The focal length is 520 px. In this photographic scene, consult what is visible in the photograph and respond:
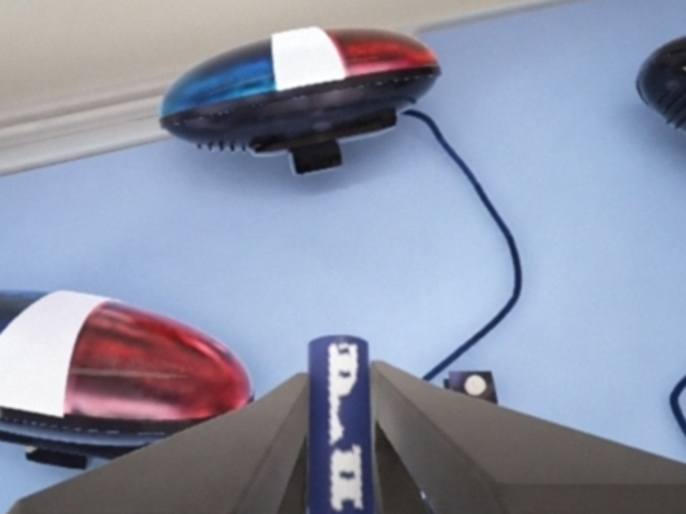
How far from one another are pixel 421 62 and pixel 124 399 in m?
0.15

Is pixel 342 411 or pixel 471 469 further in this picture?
pixel 342 411

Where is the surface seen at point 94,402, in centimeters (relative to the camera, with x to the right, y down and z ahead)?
(-6.4, 3.7, 12.9)

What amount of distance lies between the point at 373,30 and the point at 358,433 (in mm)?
149

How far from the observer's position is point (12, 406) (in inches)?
4.98

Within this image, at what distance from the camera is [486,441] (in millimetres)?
49

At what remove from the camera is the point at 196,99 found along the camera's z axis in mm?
183

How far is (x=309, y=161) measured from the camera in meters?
0.20

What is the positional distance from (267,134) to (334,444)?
4.88 inches

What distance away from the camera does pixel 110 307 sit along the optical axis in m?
0.15

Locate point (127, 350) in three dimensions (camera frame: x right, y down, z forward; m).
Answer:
(-0.058, 0.026, 0.136)

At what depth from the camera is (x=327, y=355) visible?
0.360 feet

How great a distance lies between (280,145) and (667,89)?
0.16m

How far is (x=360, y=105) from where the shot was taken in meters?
0.19

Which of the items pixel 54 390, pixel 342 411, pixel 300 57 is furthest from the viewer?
pixel 300 57

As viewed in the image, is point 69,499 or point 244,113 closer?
point 69,499

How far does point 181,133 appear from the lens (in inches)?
7.57
